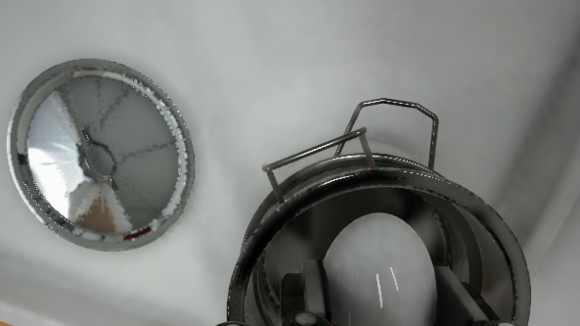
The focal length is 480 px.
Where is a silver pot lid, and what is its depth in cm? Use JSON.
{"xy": [80, 150], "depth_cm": 24.7}
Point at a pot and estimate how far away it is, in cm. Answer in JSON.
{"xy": [379, 149], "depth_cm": 19.9}
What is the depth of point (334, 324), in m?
0.15
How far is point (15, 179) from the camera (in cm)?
25.4
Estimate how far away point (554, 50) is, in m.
0.22
